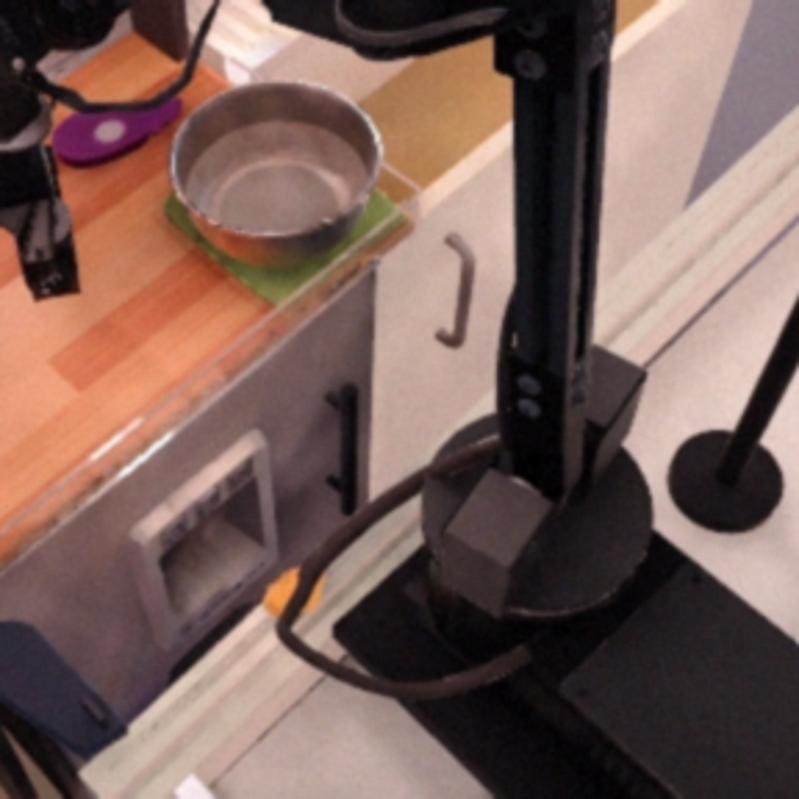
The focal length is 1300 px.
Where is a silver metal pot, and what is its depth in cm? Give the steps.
Position in the image: (256, 176)
Edge pixels: (183, 124), (362, 214)
Size in pixels = sqrt((362 - 183)^2 + (214 - 124)^2) = 200 px
Real size: about 12.0 cm
Depth = focal length * real size / size in pixels = 1300 * 12.0 / 200 = 78.0 cm
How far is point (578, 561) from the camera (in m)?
0.535
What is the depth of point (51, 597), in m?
0.794
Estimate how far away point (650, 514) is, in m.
0.543
